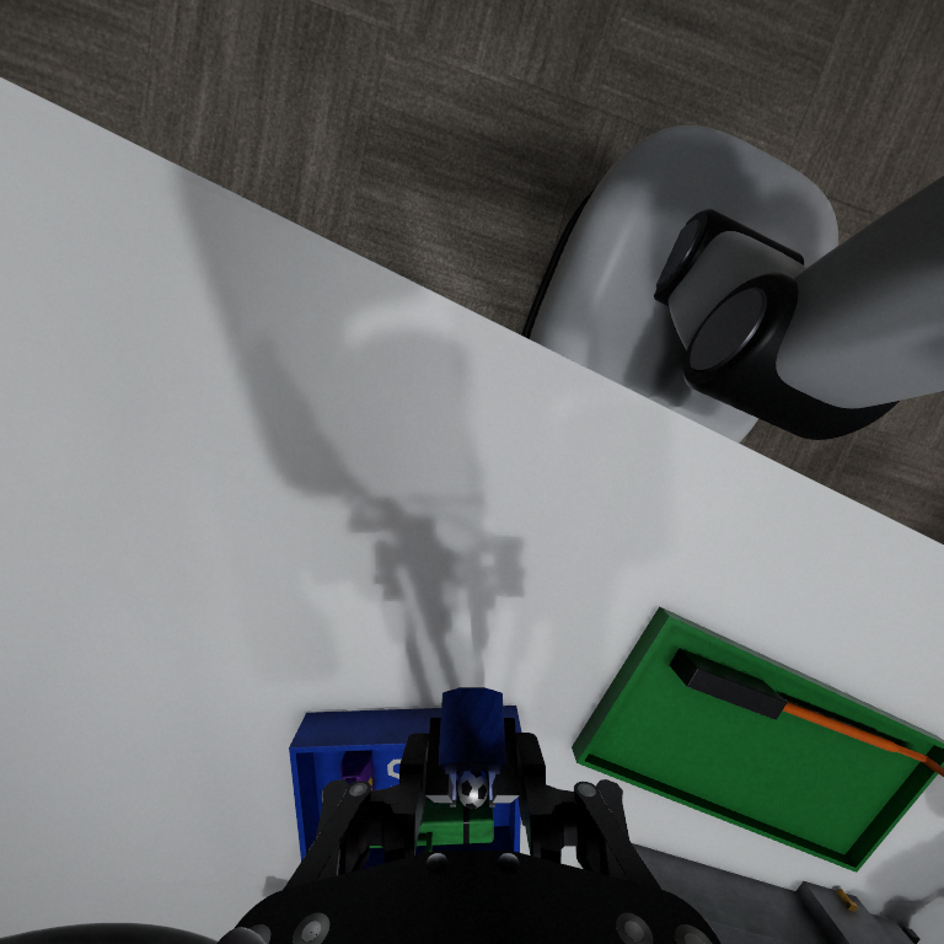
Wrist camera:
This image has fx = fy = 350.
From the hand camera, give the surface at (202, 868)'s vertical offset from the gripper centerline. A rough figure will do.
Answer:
down 7 inches
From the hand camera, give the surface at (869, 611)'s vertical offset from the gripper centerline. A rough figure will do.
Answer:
up 1 inch
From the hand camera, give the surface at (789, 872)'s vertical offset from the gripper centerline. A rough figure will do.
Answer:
down 8 inches
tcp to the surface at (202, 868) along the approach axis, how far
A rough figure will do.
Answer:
6 inches
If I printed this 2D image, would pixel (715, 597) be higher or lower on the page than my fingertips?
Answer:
higher
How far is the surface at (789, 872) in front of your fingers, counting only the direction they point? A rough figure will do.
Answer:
7 inches
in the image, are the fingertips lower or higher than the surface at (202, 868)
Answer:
higher
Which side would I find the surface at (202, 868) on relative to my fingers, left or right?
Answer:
left
